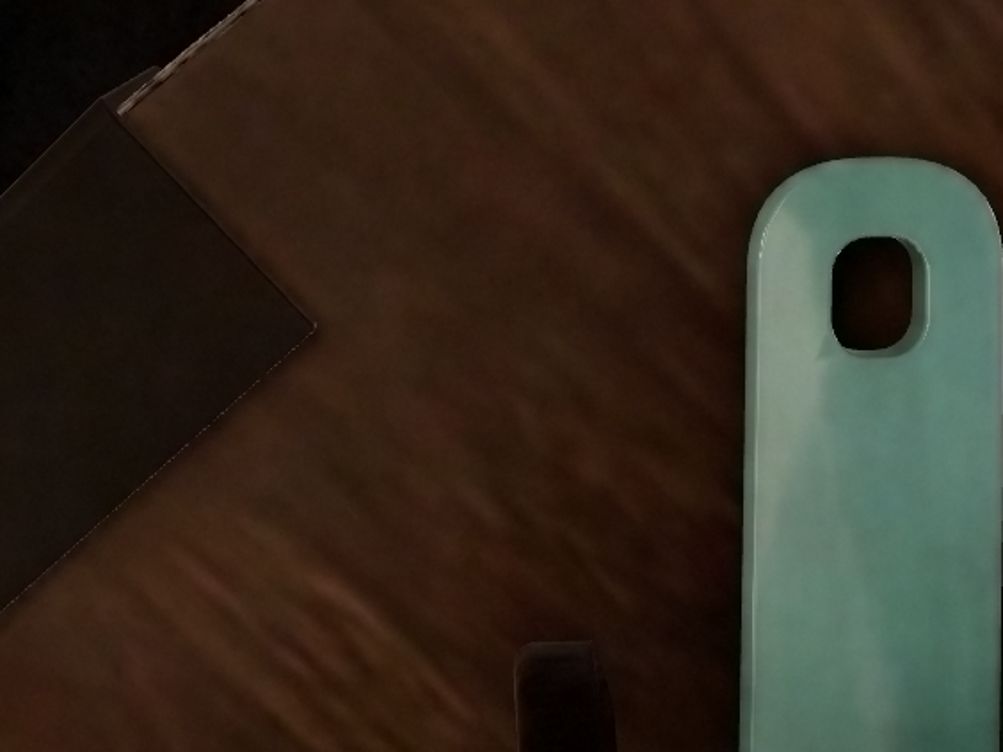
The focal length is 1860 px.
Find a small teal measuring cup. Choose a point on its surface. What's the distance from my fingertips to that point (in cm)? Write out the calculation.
Where the fingertips would meet: at (849, 721), depth ≈ 16.7 cm
Small teal measuring cup: at (849, 662), depth ≈ 16.1 cm
Ahead = object depth − fingertip depth = 16.1 − 16.7 = -0.6 cm
Right of the fingertips ≈ -0.1 cm
Down from the fingertips ≈ -0.6 cm
Straight-line distance = √(ahead² + right² + down²) = √((-0.6)² + (-0.1)² + (-0.6)²) = 0.9 cm
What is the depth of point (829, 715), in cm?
16.1
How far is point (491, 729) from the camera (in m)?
0.18
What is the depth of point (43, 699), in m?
0.19
